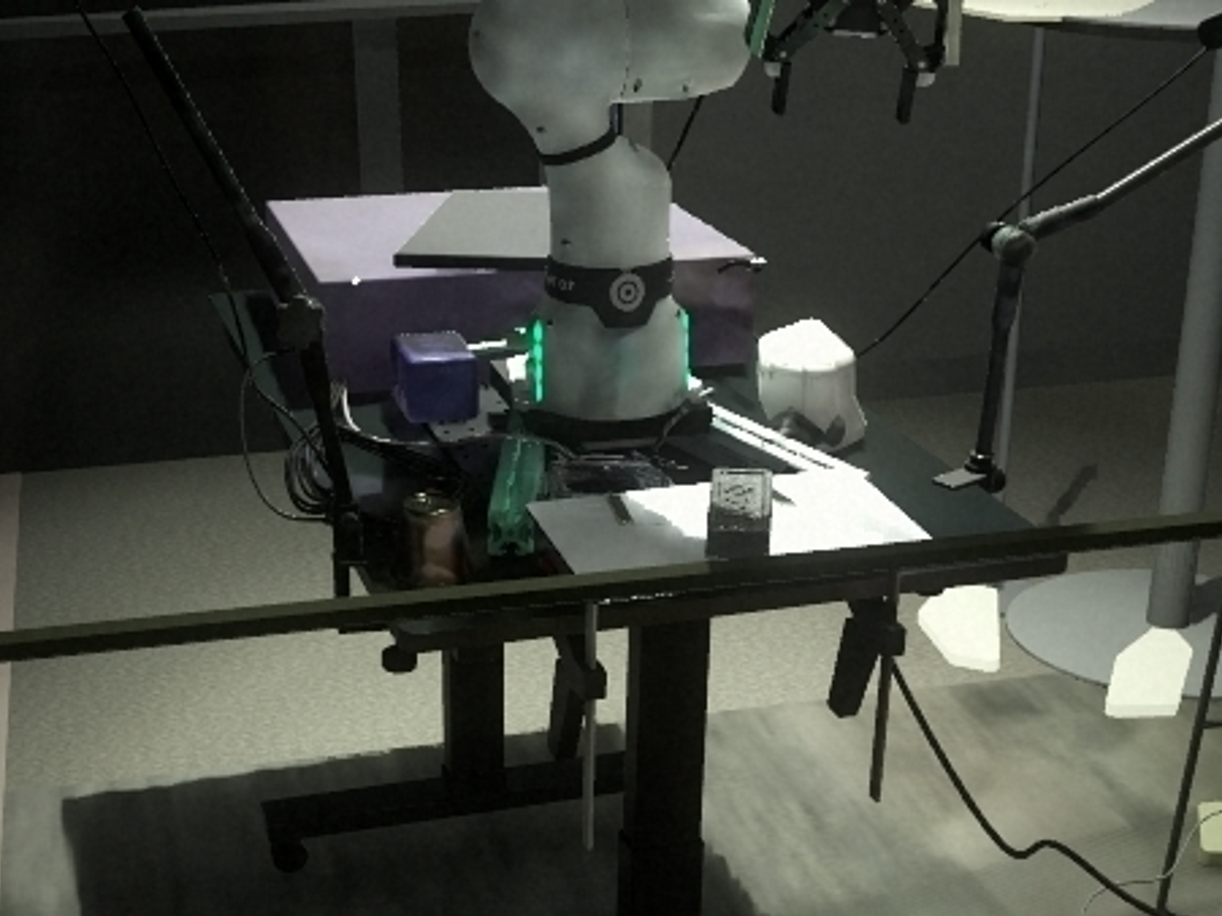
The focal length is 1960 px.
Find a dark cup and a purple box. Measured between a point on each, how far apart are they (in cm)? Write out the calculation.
Dark cup: pixel (421, 546), depth ≈ 161.6 cm
Purple box: pixel (443, 380), depth ≈ 195.7 cm
Offset across the image ≈ 18.4 cm
Depth offset = 195.7 - 161.6 = 34.1 cm
Total distance = √(offset across the image² + depth offset²) = √(18.4² + 34.1²) = 38.7 cm
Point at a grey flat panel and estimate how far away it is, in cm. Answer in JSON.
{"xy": [497, 239], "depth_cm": 211.2}
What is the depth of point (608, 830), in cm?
275.4
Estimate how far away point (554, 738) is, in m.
1.680
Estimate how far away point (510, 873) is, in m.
2.653
